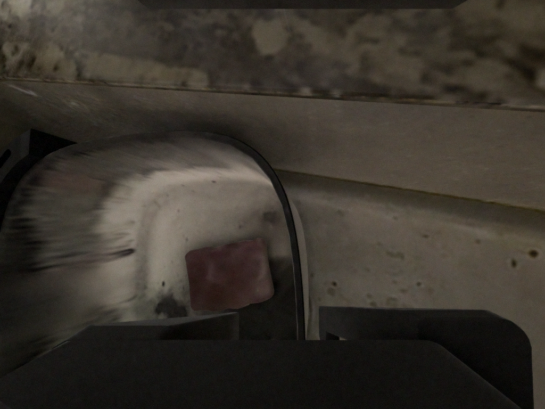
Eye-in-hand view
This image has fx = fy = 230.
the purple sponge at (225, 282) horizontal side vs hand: left
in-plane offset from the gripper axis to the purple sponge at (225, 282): 53 mm to the left, 19 mm down
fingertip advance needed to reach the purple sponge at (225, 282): 128 mm
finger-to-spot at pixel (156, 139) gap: 133 mm
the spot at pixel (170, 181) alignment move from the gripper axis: 116 mm to the left, 89 mm up
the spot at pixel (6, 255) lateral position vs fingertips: 205 mm to the left
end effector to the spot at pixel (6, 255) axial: 59 mm
